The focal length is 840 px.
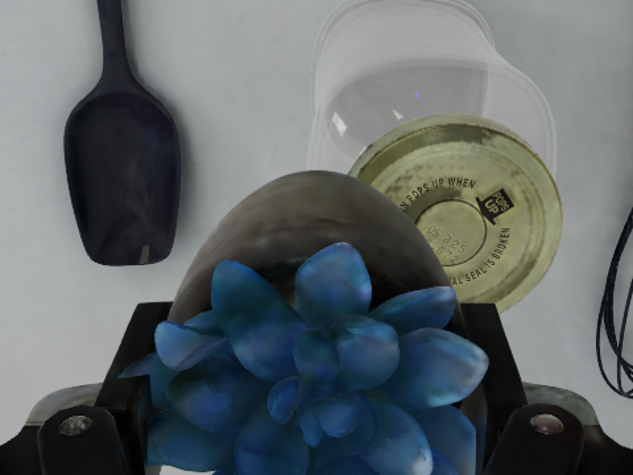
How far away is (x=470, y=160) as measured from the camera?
0.759ft

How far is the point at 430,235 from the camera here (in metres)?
0.241

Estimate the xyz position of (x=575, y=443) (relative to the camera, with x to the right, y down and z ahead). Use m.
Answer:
(0.039, 0.031, 0.125)

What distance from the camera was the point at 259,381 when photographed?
0.149 meters

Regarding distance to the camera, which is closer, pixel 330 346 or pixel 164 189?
pixel 330 346

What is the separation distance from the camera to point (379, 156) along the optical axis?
0.230m

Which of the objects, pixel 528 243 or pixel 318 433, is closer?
pixel 318 433

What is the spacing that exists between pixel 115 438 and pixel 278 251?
0.142 ft

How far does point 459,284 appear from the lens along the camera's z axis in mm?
249

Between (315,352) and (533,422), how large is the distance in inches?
1.43

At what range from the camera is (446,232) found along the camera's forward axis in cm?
24.1

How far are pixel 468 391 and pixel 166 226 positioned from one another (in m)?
0.288

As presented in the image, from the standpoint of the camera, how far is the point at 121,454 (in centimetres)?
12.4

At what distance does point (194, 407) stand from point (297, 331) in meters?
0.022

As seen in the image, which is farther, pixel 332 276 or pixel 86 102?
pixel 86 102

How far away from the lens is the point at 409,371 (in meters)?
0.144

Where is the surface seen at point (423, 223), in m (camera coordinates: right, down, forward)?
(0.031, -0.004, 0.240)
